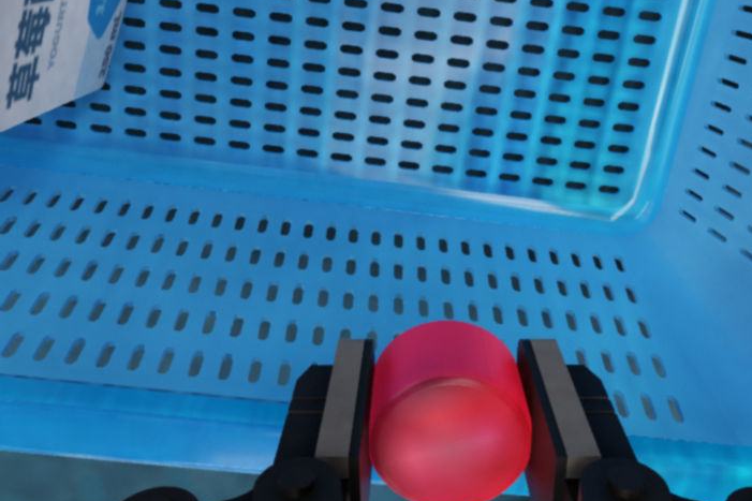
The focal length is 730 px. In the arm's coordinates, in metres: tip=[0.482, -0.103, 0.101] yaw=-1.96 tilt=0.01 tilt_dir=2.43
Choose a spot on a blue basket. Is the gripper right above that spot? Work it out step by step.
Blue basket: pixel (734, 367)
Where the gripper would land: (431, 181)
Gap right in the picture ≈ 0.085 m
Gap up in the picture ≈ -0.032 m
Picture right, in the arm's axes = (cos(yaw), sin(yaw)) = (cos(-1.96), sin(-1.96)) = (-0.379, -0.925)
Picture up, in the arm's axes = (-sin(yaw), cos(yaw)) = (0.925, -0.379)
Move = gap right × picture right + gap up × picture up = 0.085 × (-0.379, -0.925) + (-0.032) × (0.925, -0.379) = (-0.062, -0.066) m
Goal = tip + move = (0.482, -0.103) + (-0.062, -0.066) = (0.420, -0.169) m
Distance to move = √((-0.062)² + (-0.066)²) = 0.091 m
Lined up (within 0.02 m)? 0.091 ≥ 0.02, so no
